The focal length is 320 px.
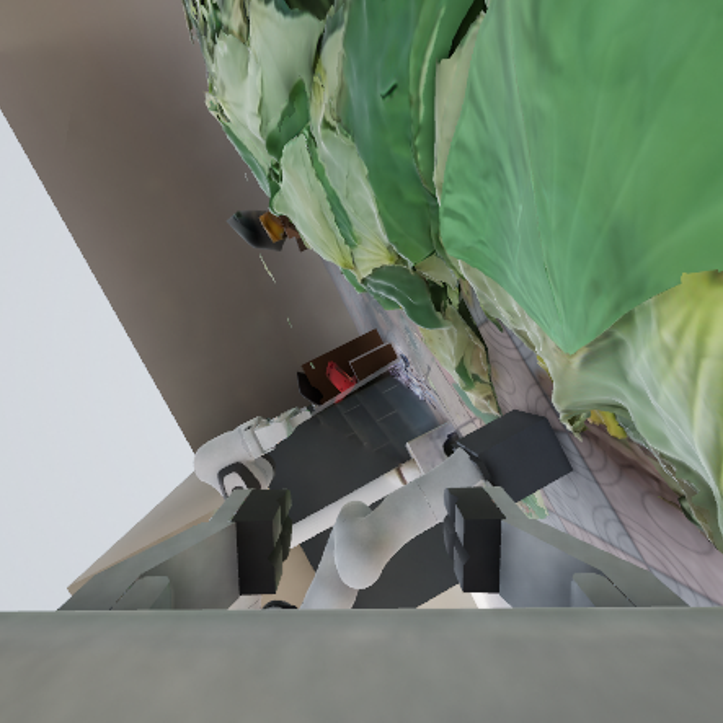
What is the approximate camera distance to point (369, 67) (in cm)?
45.4

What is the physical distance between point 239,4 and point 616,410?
1.157 meters

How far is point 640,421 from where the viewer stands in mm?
305

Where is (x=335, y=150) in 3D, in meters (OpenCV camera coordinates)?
(-0.051, -0.417, 0.620)

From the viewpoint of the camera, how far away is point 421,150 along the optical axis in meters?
0.461

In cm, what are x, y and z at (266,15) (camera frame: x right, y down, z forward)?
(-20.5, -75.2, 67.5)

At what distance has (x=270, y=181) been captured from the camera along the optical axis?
893 millimetres

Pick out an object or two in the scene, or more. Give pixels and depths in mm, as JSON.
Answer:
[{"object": "pale leaf", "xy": [235, 85], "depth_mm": 818}]

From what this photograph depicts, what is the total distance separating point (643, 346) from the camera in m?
0.207

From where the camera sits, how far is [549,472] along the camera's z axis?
744mm

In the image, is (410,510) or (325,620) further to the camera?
(410,510)

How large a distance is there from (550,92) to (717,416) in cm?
21.2

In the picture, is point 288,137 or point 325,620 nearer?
point 325,620

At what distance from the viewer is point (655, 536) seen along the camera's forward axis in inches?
23.42

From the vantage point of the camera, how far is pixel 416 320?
885 mm

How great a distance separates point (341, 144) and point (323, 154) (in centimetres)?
9.5

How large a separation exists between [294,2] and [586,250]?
0.893 metres

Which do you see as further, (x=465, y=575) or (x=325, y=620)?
(x=465, y=575)
